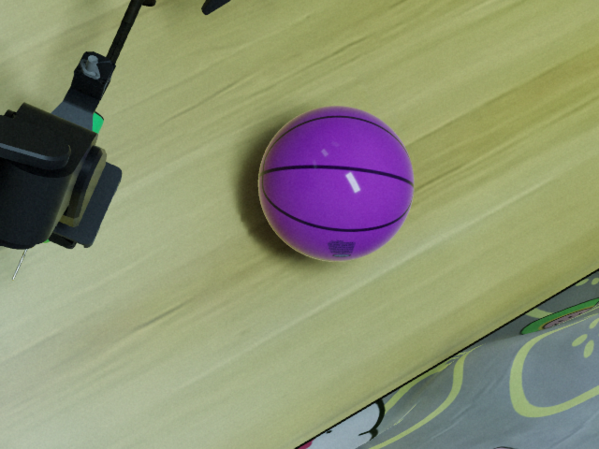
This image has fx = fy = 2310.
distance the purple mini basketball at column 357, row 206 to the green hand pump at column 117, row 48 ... 0.2 m
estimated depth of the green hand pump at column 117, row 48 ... 1.9 m
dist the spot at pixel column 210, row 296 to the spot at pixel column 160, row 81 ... 0.2 m
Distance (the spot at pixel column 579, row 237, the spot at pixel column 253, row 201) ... 0.3 m
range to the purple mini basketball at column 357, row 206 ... 1.9 m
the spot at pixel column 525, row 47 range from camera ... 2.1 m
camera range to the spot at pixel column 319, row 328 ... 2.0 m
